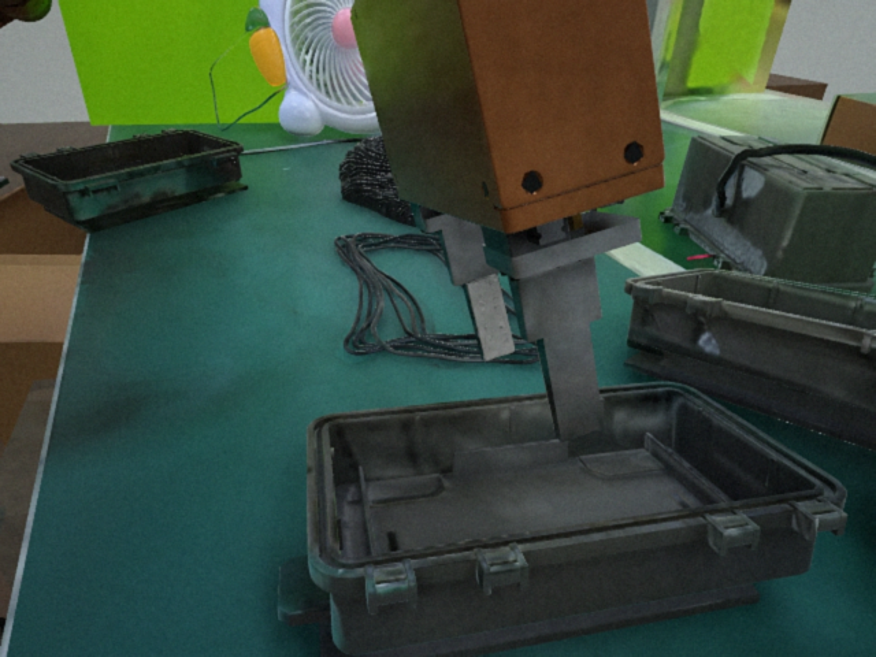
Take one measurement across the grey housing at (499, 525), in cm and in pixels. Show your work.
Real size: about 17.6 cm
Endpoints: (308, 544), (846, 491)
Apparent size = sqrt((846 - 308)^2 + (544 - 491)^2) = 541 px
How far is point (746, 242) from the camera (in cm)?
46.4
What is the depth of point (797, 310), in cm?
33.3
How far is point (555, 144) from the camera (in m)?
0.14
